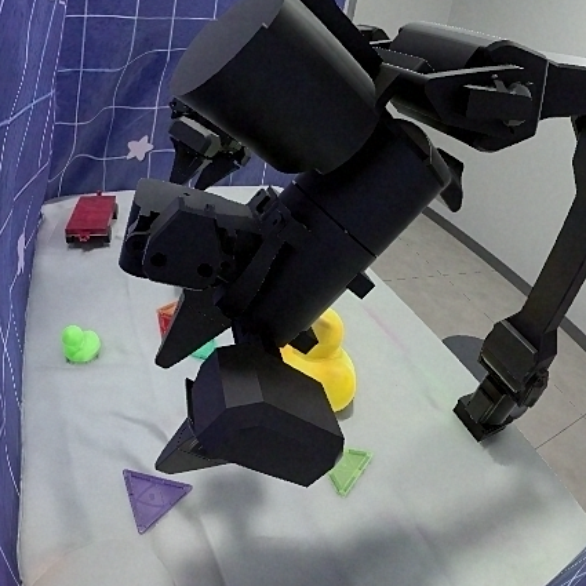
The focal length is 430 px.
the purple triangle tile located at (x=149, y=497) to point (x=112, y=367) straight line: 188 millimeters.
the purple triangle tile located at (x=149, y=497) depth (from camera): 352 millimeters.
viewer distance to the lime green triangle tile located at (x=341, y=483): 409 millimeters.
greater camera distance (the red toy cart located at (x=97, y=211), point (x=54, y=494)): The red toy cart located at (x=97, y=211).
